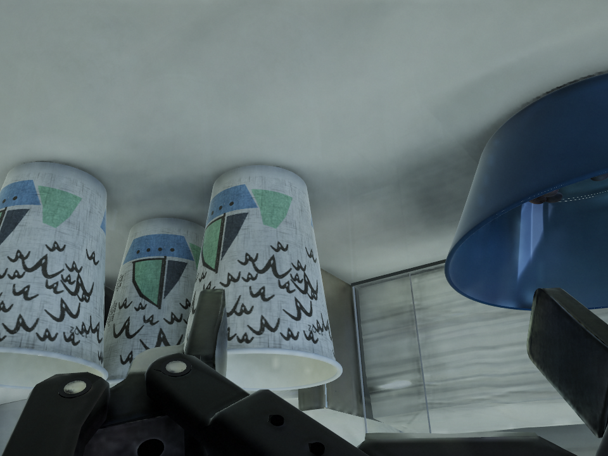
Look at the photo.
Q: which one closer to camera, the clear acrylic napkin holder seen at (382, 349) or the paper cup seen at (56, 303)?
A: The paper cup.
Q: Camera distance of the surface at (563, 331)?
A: 145 mm.
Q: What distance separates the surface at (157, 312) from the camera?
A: 340 mm.
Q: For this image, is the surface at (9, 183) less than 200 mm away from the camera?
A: No.
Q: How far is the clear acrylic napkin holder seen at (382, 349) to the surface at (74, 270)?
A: 258 mm.
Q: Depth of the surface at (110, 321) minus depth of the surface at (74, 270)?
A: 58 mm.
